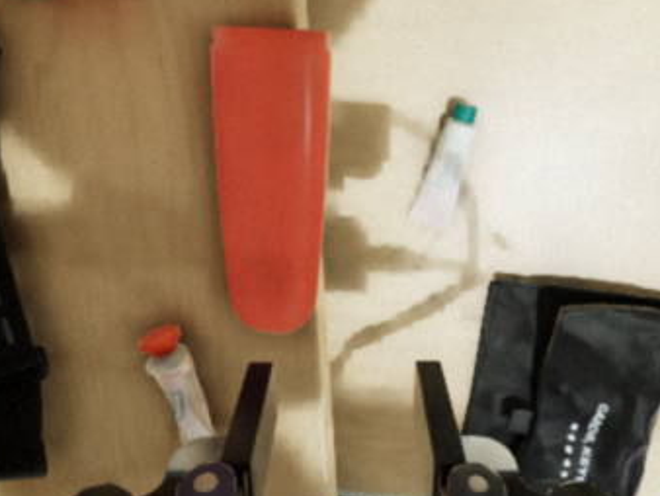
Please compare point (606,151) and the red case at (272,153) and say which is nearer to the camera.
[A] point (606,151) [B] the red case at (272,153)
[B] the red case at (272,153)

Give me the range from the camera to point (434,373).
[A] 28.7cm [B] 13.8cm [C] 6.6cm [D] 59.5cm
[B] 13.8cm

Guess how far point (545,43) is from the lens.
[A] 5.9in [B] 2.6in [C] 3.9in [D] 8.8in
[D] 8.8in

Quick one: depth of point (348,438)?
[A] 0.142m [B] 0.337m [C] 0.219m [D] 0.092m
[B] 0.337m

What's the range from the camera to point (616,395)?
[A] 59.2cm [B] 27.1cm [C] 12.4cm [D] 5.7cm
[B] 27.1cm

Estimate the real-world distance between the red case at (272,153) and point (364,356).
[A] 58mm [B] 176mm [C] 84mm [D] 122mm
[B] 176mm

